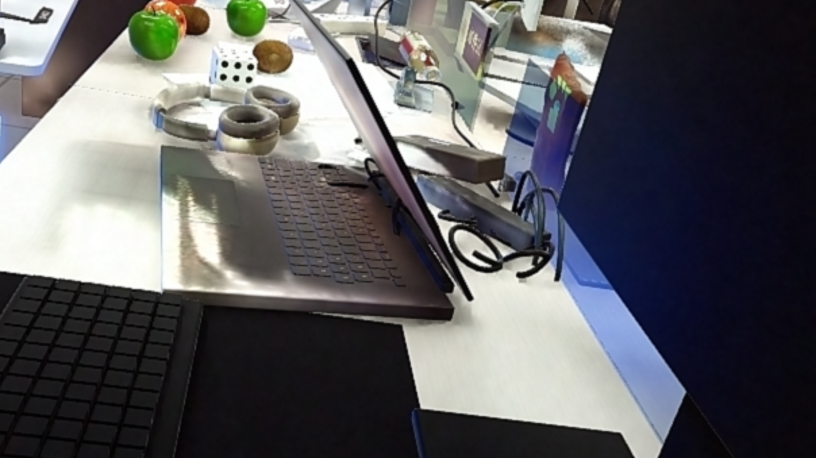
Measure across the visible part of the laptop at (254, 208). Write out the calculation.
True size ≈ 22.9 cm
Endpoints: (160, 256), (393, 139)
Apparent size = √((393 - 160)² + (256 - 139)²) = 261 px
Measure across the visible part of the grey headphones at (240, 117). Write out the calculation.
True size ≈ 19.1 cm
Endpoints: (152, 108), (297, 124)
Apparent size = √((297 - 152)² + (124 - 108)²) = 146 px
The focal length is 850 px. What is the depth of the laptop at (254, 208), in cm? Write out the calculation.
Depth = focal length · true size / apparent size = 850 · 22.9 / 261 = 74.6 cm
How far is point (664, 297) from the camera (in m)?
0.516
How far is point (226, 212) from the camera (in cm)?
84.4
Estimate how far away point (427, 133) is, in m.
1.300
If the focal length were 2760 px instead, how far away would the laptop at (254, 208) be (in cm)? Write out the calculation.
Depth = focal length · true size / apparent size = 2760 · 22.9 / 261 = 242.2 cm
